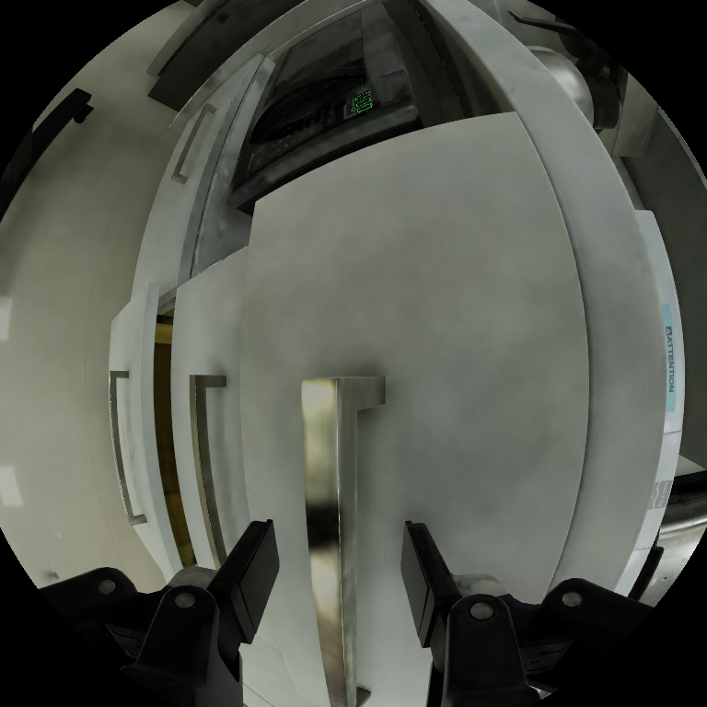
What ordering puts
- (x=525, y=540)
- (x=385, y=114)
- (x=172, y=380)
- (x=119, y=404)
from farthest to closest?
(x=119, y=404) > (x=172, y=380) > (x=385, y=114) > (x=525, y=540)

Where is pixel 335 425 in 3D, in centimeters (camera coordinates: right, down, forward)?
(-0.5, 1.9, 6.9)

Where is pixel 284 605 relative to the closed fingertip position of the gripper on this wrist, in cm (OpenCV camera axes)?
(-4.0, 9.9, 4.3)

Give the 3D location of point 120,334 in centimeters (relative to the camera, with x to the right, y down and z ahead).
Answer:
(-41.1, -3.3, 35.4)

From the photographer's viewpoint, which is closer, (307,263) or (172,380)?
(307,263)

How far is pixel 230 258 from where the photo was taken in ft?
0.735

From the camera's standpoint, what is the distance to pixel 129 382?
0.949 ft

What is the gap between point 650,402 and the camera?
0.052 m

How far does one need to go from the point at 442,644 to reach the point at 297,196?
7.07 inches

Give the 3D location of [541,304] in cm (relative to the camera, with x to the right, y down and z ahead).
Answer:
(5.8, -1.5, 6.9)

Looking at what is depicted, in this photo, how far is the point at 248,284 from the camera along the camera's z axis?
0.141 m

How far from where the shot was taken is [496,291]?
7.7cm

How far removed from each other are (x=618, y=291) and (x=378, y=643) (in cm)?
19.3

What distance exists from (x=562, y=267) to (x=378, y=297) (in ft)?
0.218

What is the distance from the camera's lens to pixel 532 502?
0.065 m

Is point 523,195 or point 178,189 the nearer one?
point 523,195

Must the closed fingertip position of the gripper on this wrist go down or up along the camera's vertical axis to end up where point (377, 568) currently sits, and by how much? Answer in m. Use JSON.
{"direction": "down", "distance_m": 0.028}

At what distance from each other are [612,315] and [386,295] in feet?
0.281

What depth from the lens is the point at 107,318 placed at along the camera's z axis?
1.576 ft

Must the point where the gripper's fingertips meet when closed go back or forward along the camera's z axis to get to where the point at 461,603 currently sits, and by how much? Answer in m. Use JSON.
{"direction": "back", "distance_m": 0.042}

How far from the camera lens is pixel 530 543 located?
62mm

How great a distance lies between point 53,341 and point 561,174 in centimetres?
83.1

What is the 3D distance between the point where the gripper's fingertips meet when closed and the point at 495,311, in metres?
0.091

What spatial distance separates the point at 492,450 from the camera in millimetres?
74

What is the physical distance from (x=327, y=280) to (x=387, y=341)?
39 mm

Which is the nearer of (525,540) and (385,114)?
(525,540)

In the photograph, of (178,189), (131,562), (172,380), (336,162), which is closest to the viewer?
(336,162)
